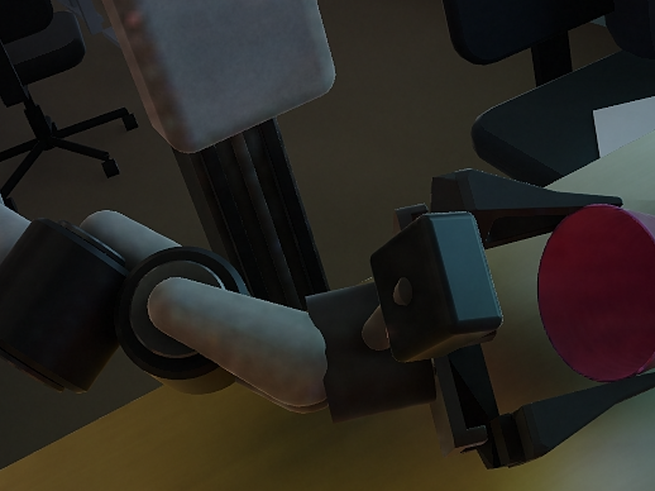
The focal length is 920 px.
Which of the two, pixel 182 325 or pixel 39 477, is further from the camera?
pixel 39 477

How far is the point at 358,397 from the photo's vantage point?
37.8 cm

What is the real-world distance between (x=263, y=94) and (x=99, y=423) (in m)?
0.32

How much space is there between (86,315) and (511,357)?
0.41 meters

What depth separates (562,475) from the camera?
607 mm

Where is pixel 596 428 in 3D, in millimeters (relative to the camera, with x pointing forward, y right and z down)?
(634, 185, 126)

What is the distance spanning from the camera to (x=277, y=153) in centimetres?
97.6

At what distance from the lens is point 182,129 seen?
79.8 cm

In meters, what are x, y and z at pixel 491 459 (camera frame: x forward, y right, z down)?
(0.400, 0.072, 0.094)

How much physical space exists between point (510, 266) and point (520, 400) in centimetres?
17.0

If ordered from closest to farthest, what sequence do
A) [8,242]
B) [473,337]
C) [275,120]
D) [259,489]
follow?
1. [473,337]
2. [8,242]
3. [259,489]
4. [275,120]

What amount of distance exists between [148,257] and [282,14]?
0.45 metres

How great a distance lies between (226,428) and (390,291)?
1.446 ft

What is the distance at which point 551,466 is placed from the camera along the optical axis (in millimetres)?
616

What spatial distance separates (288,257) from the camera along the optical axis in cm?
105.3

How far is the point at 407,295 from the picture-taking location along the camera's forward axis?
310mm

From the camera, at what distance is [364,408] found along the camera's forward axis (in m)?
0.38

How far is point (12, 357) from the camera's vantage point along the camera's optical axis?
384 mm

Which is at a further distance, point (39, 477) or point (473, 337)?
point (39, 477)

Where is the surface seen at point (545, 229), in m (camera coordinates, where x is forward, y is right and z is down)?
(0.425, 0.101, -0.007)

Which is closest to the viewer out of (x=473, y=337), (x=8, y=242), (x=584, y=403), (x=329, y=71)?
(x=473, y=337)

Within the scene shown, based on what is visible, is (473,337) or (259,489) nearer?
(473,337)

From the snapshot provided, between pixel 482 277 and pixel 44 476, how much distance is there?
547 millimetres
